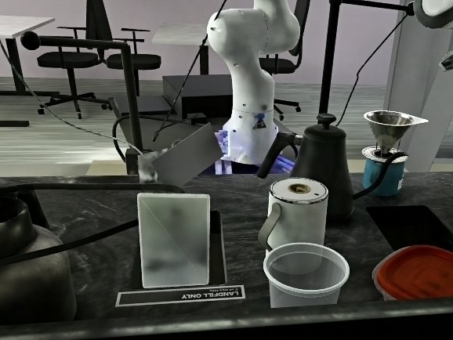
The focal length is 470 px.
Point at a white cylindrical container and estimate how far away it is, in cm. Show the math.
Position in the image: (286, 229)
Opposite edges: (268, 215), (325, 220)
Size in the image = √((325 − 268)² + (220 − 215)²) = 57 px
Physical size ≈ 9.2 cm
Depth = focal length × physical size / size in the image = 470 × 9.2 / 57 = 75.9 cm
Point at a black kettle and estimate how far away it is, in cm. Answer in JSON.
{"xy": [316, 164], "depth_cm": 86.8}
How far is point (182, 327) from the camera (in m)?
0.487
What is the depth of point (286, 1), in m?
1.139
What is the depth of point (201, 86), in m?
1.936
